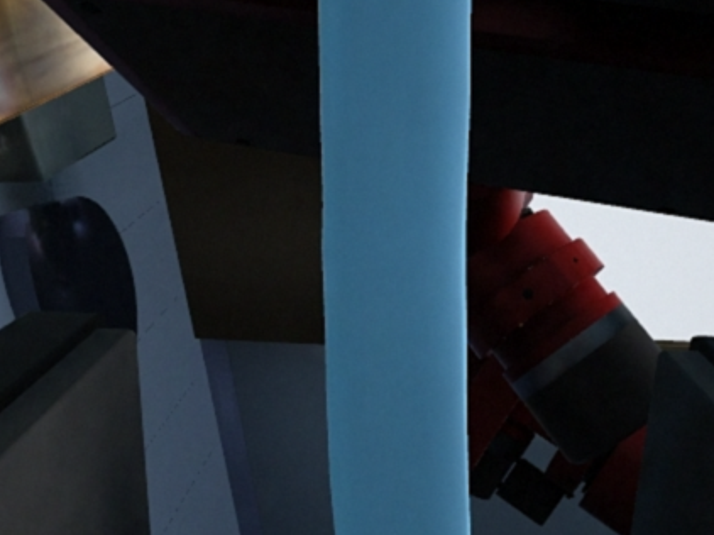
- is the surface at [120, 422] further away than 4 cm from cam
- yes
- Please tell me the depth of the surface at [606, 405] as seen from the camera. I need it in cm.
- 28.5 cm
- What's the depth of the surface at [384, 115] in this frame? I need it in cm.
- 6.9 cm
